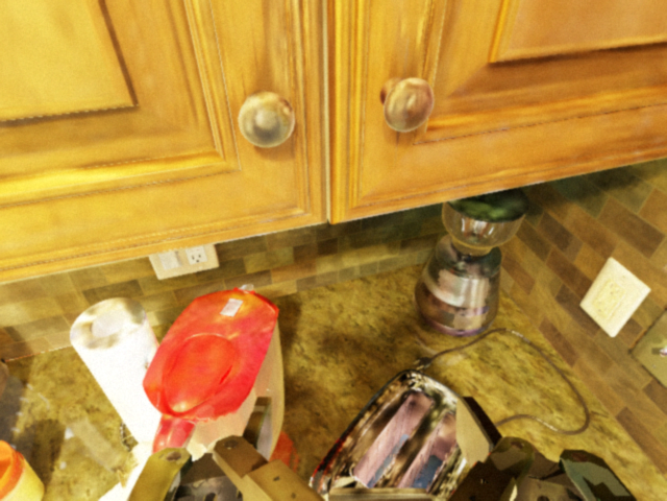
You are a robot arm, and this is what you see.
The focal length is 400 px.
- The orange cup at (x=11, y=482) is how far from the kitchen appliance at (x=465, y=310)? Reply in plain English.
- The distance is about 29.9 inches.
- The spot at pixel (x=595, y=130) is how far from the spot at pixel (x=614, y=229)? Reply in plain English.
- The distance is about 15.9 inches.
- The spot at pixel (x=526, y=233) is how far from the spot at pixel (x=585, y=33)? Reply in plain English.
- The distance is about 24.5 inches.
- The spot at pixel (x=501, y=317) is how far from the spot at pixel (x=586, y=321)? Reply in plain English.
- The distance is about 6.9 inches.
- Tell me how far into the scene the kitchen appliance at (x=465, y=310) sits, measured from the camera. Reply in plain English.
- Around 31.1 inches.
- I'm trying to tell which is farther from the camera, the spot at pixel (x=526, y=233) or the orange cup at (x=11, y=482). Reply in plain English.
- My answer is the spot at pixel (x=526, y=233).
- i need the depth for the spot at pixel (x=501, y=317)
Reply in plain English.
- 34.3 inches, roughly.
